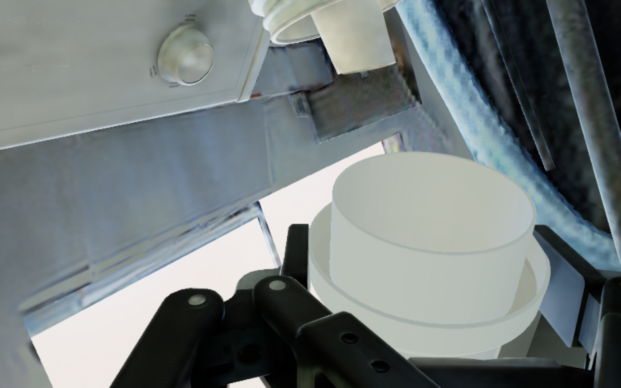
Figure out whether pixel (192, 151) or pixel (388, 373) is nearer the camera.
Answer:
For pixel (388, 373) versus pixel (192, 151), closer to the camera is pixel (388, 373).
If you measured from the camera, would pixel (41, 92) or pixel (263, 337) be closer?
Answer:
Of pixel (41, 92) and pixel (263, 337), the lower depth value goes to pixel (263, 337).
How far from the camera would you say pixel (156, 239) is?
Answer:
Along the camera's viewing axis, pixel (156, 239) is 82.3 centimeters out.
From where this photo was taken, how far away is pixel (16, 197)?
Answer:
In this image, the depth of pixel (16, 197) is roughly 66.5 centimeters.
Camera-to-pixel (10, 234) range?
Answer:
The distance between the lens and pixel (10, 234) is 65.2 centimeters.
